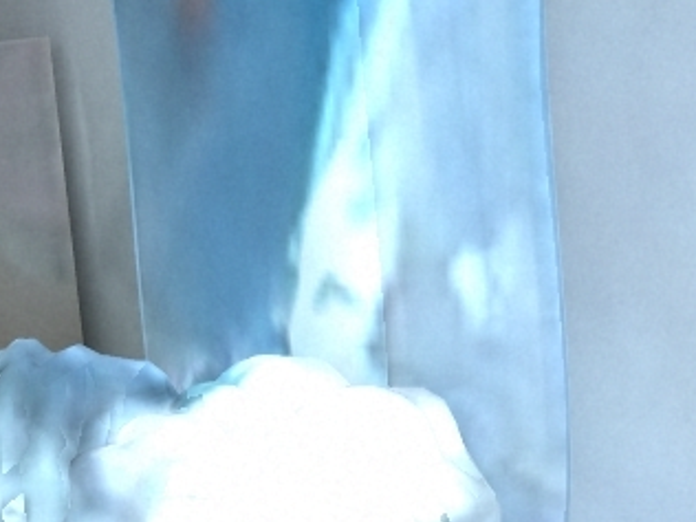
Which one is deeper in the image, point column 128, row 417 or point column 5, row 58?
Looks like point column 5, row 58.

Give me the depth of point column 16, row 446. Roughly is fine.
About 37 cm from the camera.

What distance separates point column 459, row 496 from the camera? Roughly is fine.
About 35 cm from the camera.

